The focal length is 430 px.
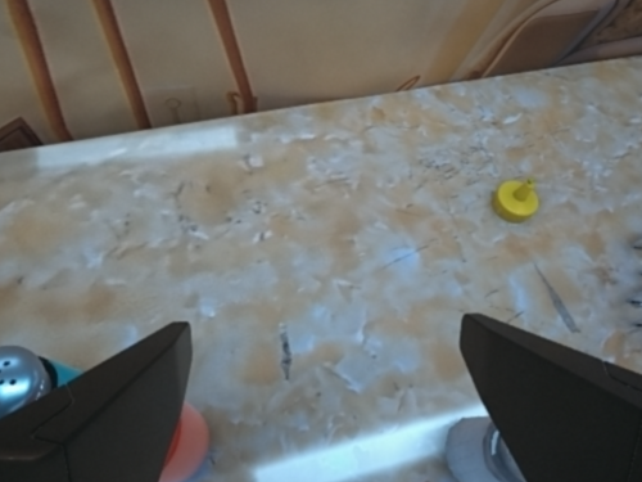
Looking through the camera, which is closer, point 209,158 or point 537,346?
point 537,346

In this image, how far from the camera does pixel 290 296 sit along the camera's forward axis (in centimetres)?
33.7

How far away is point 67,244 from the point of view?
335 millimetres

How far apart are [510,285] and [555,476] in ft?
1.00

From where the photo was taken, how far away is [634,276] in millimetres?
382

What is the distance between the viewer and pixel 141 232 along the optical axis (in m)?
0.35

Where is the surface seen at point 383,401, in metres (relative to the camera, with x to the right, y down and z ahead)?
(0.044, 0.113, 0.311)

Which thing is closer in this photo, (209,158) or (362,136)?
(209,158)

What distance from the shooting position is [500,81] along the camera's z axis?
47.8 centimetres

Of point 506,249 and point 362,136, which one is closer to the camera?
point 506,249

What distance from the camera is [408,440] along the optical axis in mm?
301

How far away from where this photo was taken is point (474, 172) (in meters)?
0.41

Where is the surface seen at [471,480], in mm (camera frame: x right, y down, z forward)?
(93, 146, 273)

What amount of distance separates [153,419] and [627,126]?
1.833 ft

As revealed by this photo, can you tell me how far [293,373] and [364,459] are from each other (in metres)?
0.07

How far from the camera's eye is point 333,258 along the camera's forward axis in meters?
0.36

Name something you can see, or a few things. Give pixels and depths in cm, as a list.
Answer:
- white seasoning bottle (465, 460): 27.2 cm

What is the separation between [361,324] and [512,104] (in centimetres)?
30.6
